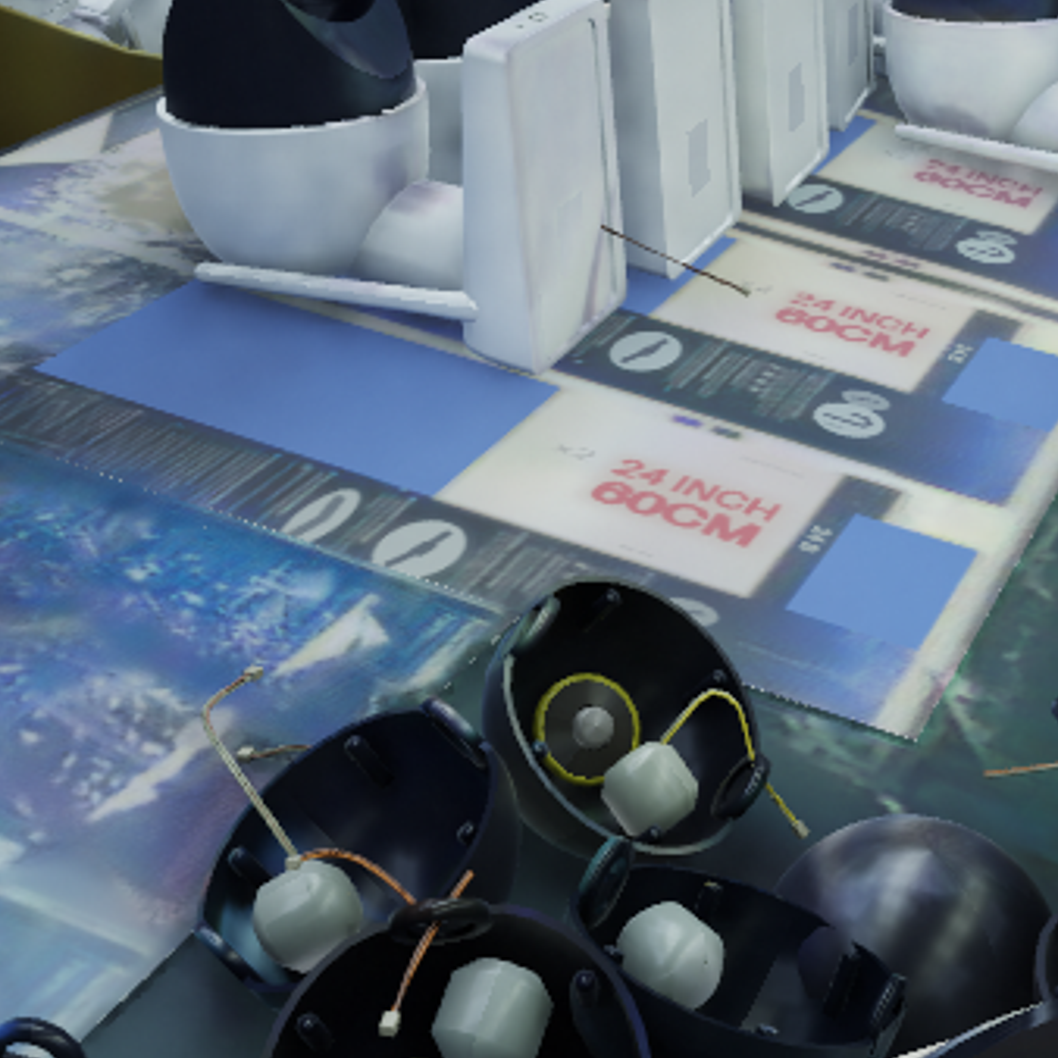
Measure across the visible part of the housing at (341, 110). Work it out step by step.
Real size ≈ 20.1 cm
Endpoints: (163, 61), (619, 188)
Size in pixels = √((619 − 163)² + (188 − 61)²) = 473 px
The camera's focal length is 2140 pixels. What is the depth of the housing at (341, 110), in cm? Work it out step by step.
Distance from the camera = focal length × real size ÷ size in pixels = 2140 × 20.1 ÷ 473 = 90.9 cm
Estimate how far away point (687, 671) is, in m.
0.669
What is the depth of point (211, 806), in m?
0.626
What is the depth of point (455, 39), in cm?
100.3
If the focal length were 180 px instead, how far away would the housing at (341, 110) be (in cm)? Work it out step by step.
Distance from the camera = focal length × real size ÷ size in pixels = 180 × 20.1 ÷ 473 = 7.6 cm
